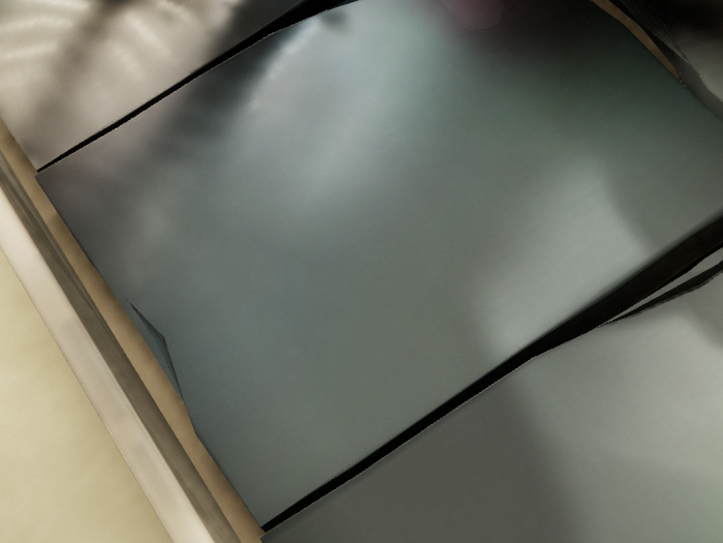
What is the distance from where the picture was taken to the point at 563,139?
196 millimetres

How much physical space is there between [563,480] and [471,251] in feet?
0.11

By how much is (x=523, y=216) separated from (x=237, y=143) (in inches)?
1.61

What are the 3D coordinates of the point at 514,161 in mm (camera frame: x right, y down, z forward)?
(20, -14, 196)

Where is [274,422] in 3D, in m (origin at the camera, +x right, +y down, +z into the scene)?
(-0.010, 0.018, 0.186)

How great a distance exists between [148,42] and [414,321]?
0.202ft

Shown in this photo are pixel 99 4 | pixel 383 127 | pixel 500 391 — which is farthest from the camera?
pixel 99 4

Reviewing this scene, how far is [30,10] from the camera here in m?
0.23

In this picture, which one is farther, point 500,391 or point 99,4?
point 99,4

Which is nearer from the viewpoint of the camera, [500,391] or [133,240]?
[500,391]

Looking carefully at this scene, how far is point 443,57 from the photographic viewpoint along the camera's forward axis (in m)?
0.21

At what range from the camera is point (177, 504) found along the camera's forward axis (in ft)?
0.51

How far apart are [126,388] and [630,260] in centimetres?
6.2

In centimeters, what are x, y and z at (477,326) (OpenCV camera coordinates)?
(1.4, 0.7, 18.7)

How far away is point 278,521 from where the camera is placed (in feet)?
0.60

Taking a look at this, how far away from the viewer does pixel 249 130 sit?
0.21 m

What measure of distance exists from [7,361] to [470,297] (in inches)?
2.60

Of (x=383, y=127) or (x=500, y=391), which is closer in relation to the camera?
(x=500, y=391)

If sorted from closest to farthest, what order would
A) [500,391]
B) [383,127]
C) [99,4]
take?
[500,391], [383,127], [99,4]

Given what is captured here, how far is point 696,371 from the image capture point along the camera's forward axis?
179 millimetres

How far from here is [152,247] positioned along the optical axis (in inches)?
7.96

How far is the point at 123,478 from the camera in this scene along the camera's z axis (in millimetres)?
200

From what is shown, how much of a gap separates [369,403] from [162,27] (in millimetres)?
69
